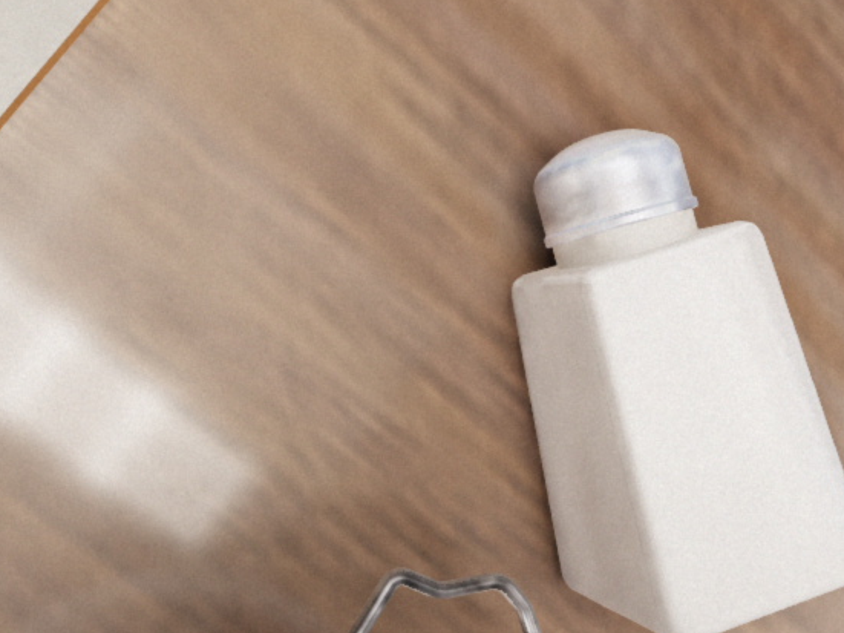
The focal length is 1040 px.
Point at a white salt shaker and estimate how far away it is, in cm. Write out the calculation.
Pixel: (647, 432)
Opposite edges: (573, 144), (738, 626)
Size in pixels = √((738 − 573)² + (626 − 144)²) = 509 px
True size ≈ 7.6 cm
Depth = focal length × true size / size in pixels = 1040 × 7.6 / 509 = 15.5 cm
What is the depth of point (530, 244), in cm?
18.3
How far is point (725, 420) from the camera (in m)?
0.15
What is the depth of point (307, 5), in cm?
17.3
